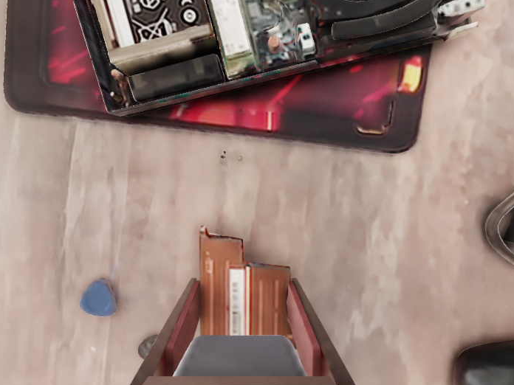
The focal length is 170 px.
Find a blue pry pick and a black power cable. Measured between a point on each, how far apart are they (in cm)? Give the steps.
Blue pry pick: at (100, 297), depth ~ 13.3 cm
Black power cable: at (489, 228), depth ~ 12.8 cm
Gap in the image plane ~ 30.9 cm
Depth gap = 13.3 - 12.8 = 0.5 cm
Straight-line distance = sqrt(gap in the image plane**2 + depth gap**2) = sqrt(30.9**2 + 0.5**2) = 30.9 cm
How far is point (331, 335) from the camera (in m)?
0.135
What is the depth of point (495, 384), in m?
0.117
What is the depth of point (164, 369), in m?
0.066
